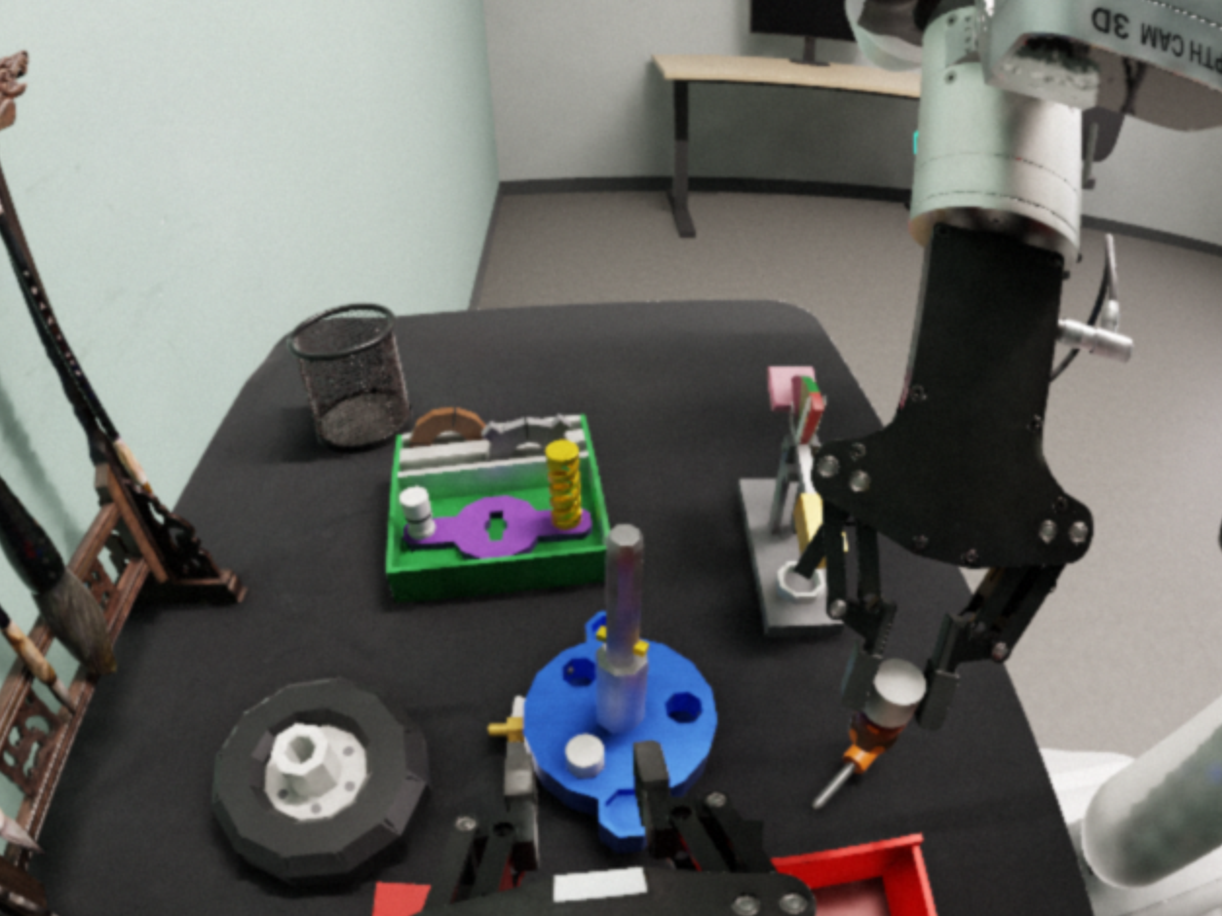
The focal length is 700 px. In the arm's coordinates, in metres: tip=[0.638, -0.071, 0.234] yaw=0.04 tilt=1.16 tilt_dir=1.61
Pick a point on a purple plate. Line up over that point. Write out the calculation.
Purple plate: at (509, 509)
Spot straight below the gripper: (589, 905)
Gap right in the picture ≈ -0.028 m
Gap up in the picture ≈ 0.255 m
Picture right, in the arm's axes = (cos(yaw), sin(yaw)) = (cos(0.04), sin(0.04)) = (0.999, 0.040)
Picture up, in the arm's axes = (-sin(yaw), cos(yaw)) = (-0.040, 0.999)
Move = gap right * picture right + gap up * picture up = -0.028 * (0.999, 0.040) + 0.255 * (-0.040, 0.999) = (-0.038, 0.254) m
Target = tip + move = (0.638, -0.071) + (-0.038, 0.254) = (0.600, 0.183) m
Distance to move = sqrt((-0.038)^2 + 0.254^2) = 0.257 m
Lined up before moving (within 0.02 m)? 0.257 >= 0.02, so no
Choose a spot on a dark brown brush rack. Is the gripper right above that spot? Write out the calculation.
Dark brown brush rack: at (158, 566)
Spot straight below the gripper: (589, 905)
Gap right in the picture ≈ -0.263 m
Gap up in the picture ≈ 0.208 m
Picture right, in the arm's axes = (cos(yaw), sin(yaw)) = (cos(0.04), sin(0.04)) = (0.999, 0.040)
Picture up, in the arm's axes = (-sin(yaw), cos(yaw)) = (-0.040, 0.999)
Move = gap right * picture right + gap up * picture up = -0.263 * (0.999, 0.040) + 0.208 * (-0.040, 0.999) = (-0.271, 0.197) m
Target = tip + move = (0.638, -0.071) + (-0.271, 0.197) = (0.367, 0.126) m
Distance to move = sqrt((-0.271)^2 + 0.197^2) = 0.335 m
Lined up (within 0.02 m)? 0.335 >= 0.02, so no
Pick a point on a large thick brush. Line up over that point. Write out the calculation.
Large thick brush: at (86, 616)
Spot straight below the gripper: (589, 905)
Gap right in the picture ≈ -0.247 m
Gap up in the picture ≈ 0.113 m
Picture right, in the arm's axes = (cos(yaw), sin(yaw)) = (cos(0.04), sin(0.04)) = (0.999, 0.040)
Picture up, in the arm's axes = (-sin(yaw), cos(yaw)) = (-0.040, 0.999)
Move = gap right * picture right + gap up * picture up = -0.247 * (0.999, 0.040) + 0.113 * (-0.040, 0.999) = (-0.251, 0.103) m
Target = tip + move = (0.638, -0.071) + (-0.251, 0.103) = (0.387, 0.032) m
Distance to move = sqrt((-0.251)^2 + 0.103^2) = 0.271 m
Lined up before moving (within 0.02 m)? 0.271 >= 0.02, so no
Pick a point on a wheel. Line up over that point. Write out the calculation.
Wheel: at (285, 784)
Spot straight below the gripper: (589, 905)
Gap right in the picture ≈ -0.150 m
Gap up in the picture ≈ 0.063 m
Picture right, in the arm's axes = (cos(yaw), sin(yaw)) = (cos(0.04), sin(0.04)) = (0.999, 0.040)
Picture up, in the arm's axes = (-sin(yaw), cos(yaw)) = (-0.040, 0.999)
Move = gap right * picture right + gap up * picture up = -0.150 * (0.999, 0.040) + 0.063 * (-0.040, 0.999) = (-0.152, 0.057) m
Target = tip + move = (0.638, -0.071) + (-0.152, 0.057) = (0.486, -0.014) m
Distance to move = sqrt((-0.152)^2 + 0.057^2) = 0.162 m
Lined up before moving (within 0.02 m)? 0.162 >= 0.02, so no
